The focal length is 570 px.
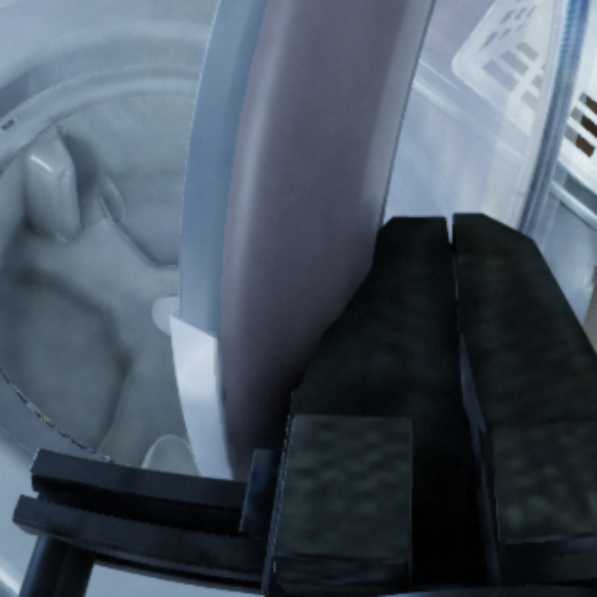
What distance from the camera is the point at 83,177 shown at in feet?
1.187

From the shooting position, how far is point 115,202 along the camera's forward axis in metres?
0.387

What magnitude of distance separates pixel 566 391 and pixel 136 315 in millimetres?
311

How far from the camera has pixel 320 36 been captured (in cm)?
4.7

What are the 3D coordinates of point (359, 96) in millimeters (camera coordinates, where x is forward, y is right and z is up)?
(52, 6, 19)

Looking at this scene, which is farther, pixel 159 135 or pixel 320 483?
pixel 159 135

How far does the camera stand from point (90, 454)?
22.0 centimetres

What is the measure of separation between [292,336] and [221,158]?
21 millimetres

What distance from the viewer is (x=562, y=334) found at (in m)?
0.057

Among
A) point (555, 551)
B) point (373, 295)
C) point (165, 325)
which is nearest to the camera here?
point (555, 551)

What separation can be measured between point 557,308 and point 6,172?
292 mm

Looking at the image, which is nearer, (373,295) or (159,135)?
(373,295)

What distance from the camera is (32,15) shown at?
0.275 m

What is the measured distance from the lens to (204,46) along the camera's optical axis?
32.3 centimetres

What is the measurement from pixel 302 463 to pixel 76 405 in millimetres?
298

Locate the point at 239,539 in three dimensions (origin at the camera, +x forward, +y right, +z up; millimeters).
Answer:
(56, -7, -25)

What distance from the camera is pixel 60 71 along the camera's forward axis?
0.288 meters

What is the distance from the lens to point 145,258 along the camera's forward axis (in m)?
0.361

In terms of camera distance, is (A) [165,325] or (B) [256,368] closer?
(B) [256,368]

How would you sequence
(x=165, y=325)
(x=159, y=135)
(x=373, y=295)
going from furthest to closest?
(x=159, y=135) > (x=165, y=325) > (x=373, y=295)

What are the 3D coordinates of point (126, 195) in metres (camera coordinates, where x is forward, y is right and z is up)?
(0.391, -0.123, 0.068)

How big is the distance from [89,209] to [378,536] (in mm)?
357
